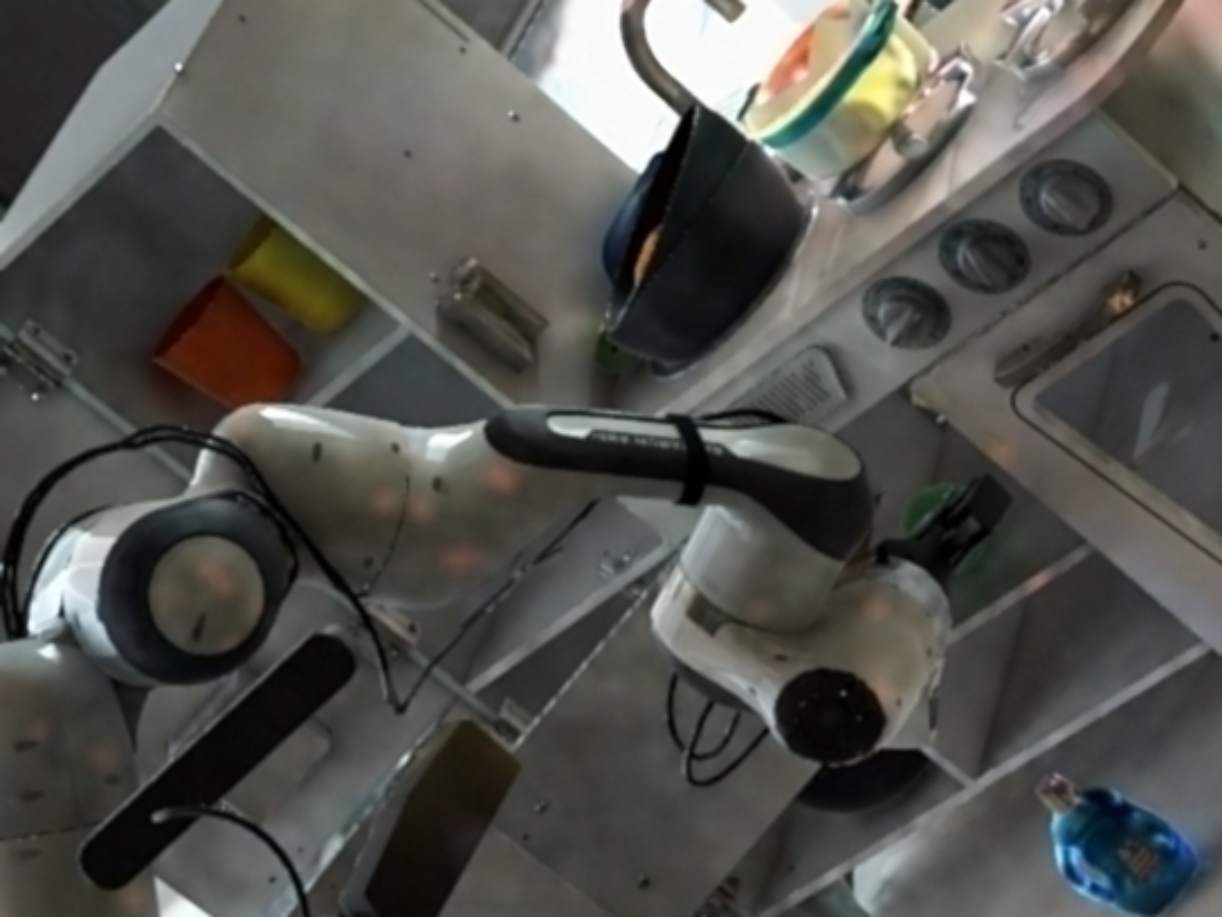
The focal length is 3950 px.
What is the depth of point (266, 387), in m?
2.796
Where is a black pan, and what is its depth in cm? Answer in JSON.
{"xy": [672, 210], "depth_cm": 260.6}
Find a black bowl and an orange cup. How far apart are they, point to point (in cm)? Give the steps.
Black bowl: at (733, 270), depth ≈ 262.1 cm
Orange cup: at (234, 353), depth ≈ 278.2 cm
Difference across the image ≈ 36.0 cm
Depth difference = 278.2 − 262.1 = 16.1 cm
Distance = √(difference across the image² + depth difference²) = √(36.0² + 16.1²) = 39.4 cm
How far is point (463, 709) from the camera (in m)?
2.899
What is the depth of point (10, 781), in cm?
227.2
